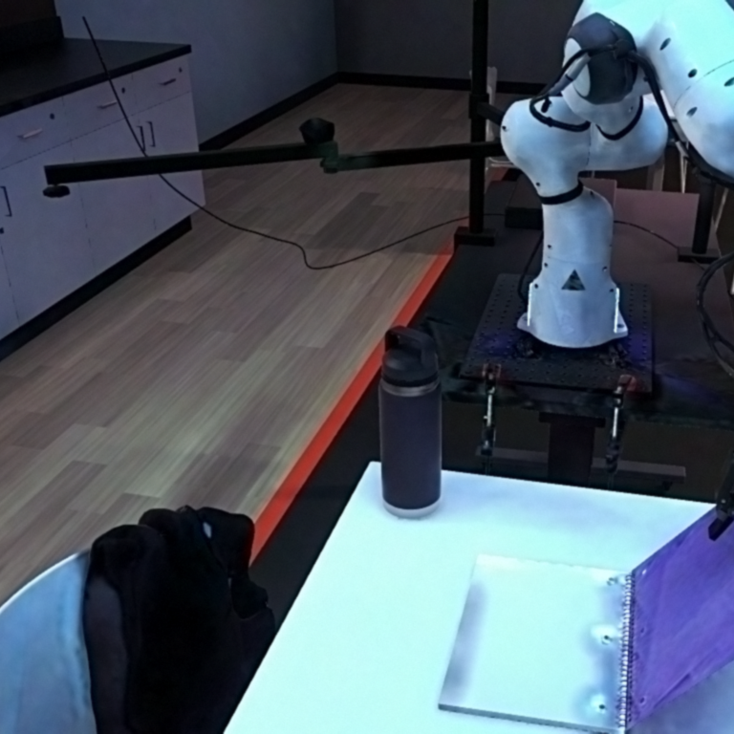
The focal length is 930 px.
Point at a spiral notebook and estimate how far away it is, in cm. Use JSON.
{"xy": [537, 648], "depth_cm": 108.4}
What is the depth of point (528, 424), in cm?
295.9
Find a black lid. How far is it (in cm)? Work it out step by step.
Pixel: (401, 363)
Endpoints: (385, 350), (437, 358)
Apparent span = sqrt((437 - 385)**2 + (358 - 350)**2) = 53 px
Real span ~ 7.2 cm
Distance from the camera = focal length * real span / apparent span = 930 * 7.2 / 53 = 126.3 cm
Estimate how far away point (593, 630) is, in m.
1.113
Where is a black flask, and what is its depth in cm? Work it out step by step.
Pixel: (419, 445)
Endpoints: (380, 447), (441, 447)
Apparent span = 441 - 380 = 61 px
Real span ~ 8.5 cm
Distance from the camera = focal length * real span / apparent span = 930 * 8.5 / 61 = 129.6 cm
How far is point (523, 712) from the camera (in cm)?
99.9
